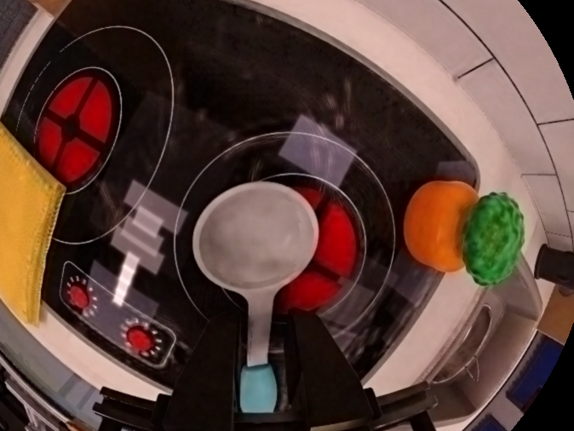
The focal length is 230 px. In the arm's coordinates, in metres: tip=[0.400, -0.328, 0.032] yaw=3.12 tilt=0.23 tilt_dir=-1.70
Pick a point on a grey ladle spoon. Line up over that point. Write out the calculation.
Grey ladle spoon: at (240, 230)
Where the gripper would land: (264, 320)
Error right in the picture ~ -0.008 m
Error up in the picture ~ 0.039 m
Picture right, in the arm's axes = (cos(yaw), sin(yaw)) = (cos(3.12), sin(3.12)) = (-1.000, 0.022)
Picture up, in the arm's axes = (-sin(yaw), cos(yaw)) = (-0.022, -1.000)
Move = error right * picture right + error up * picture up = -0.008 * (-1.000, 0.022) + 0.039 * (-0.022, -1.000) = (0.007, -0.039) m
New position = tip + move = (0.400, -0.328) + (0.007, -0.039) = (0.407, -0.367) m
Distance to move = sqrt(0.007**2 + (-0.039)**2) = 0.040 m
Lined up to begin with (within 0.02 m)? 0.040 >= 0.02, so no
